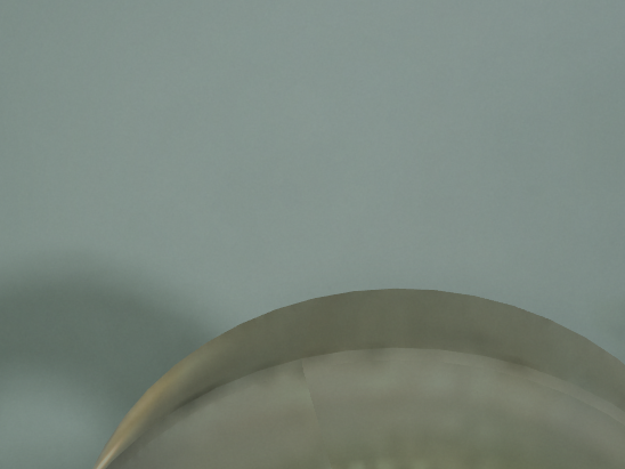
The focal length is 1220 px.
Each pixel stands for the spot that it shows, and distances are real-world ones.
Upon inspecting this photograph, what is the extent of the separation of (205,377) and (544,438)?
0.93 inches

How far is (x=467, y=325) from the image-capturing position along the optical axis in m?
0.09

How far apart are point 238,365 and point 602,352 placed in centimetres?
2.8

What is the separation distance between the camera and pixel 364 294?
0.09 metres

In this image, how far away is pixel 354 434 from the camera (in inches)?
3.20

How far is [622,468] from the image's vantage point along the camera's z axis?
8.1 cm

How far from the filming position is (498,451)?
0.08 metres

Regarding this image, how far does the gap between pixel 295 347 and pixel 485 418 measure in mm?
14

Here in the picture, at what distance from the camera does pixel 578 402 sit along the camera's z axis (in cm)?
8.0

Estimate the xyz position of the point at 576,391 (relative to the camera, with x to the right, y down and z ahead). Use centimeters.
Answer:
(1.7, 1.0, 8.0)

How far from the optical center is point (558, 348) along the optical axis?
0.09 m

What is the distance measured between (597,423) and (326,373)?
0.02 metres

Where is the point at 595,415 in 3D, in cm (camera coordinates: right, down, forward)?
(1.9, 1.2, 8.0)

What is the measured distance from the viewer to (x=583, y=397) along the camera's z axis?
80 mm

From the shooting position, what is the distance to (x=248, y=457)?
3.24 inches

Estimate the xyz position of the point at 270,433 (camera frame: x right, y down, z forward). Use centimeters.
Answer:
(-0.3, 1.3, 8.2)

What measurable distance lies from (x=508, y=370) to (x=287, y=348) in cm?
1.5
